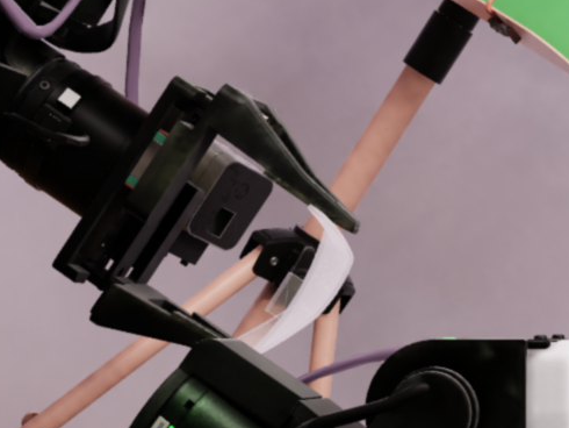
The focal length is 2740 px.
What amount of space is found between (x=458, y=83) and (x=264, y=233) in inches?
15.70

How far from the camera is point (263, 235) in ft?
4.81

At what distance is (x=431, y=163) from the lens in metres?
1.84

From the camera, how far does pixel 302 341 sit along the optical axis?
73.05 inches

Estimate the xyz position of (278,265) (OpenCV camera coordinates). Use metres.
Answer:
(-0.003, 0.028, 1.468)

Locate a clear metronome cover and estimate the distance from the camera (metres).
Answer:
(310, 302), 1.220 metres

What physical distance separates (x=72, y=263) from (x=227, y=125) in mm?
95

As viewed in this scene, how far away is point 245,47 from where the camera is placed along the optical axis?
1.85 meters

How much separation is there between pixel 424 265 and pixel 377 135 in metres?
0.39

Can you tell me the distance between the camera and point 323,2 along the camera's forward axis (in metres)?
1.84

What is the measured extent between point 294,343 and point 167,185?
2.169 ft

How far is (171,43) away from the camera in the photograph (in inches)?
72.90

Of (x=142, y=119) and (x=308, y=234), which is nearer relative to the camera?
(x=142, y=119)

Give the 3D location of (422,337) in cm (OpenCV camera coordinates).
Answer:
(9.3, 8.3, 184.7)

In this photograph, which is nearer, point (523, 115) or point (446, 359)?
point (446, 359)

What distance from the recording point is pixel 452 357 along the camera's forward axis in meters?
1.07

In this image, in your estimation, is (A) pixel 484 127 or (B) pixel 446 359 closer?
(B) pixel 446 359

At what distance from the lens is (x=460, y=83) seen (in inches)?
72.21
